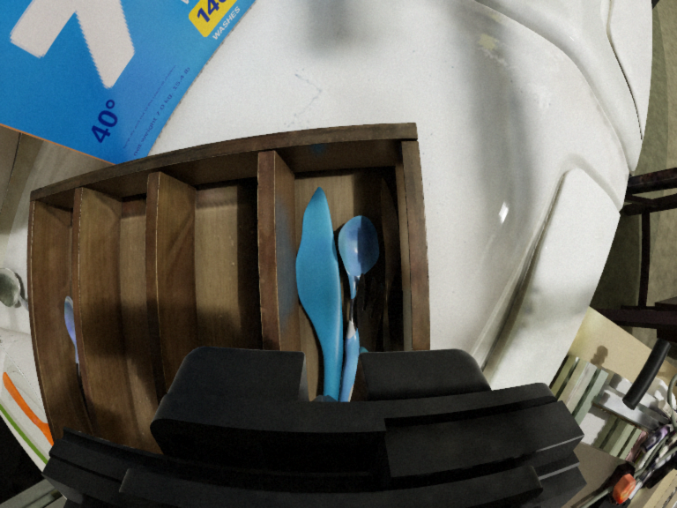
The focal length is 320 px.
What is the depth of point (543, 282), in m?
0.197
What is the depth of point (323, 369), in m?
0.187
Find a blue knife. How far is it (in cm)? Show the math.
Position in the image: (312, 277)
Endpoints: (299, 297), (341, 292)
Size in the image = sqrt((341 - 299)^2 + (297 - 292)^2) = 42 px
Actual size: about 2.4 cm
Depth = focal length * actual size / size in the image = 320 * 2.4 / 42 = 18.3 cm
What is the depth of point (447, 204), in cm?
19.0
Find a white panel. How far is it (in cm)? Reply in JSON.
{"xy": [550, 326], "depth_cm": 21.6}
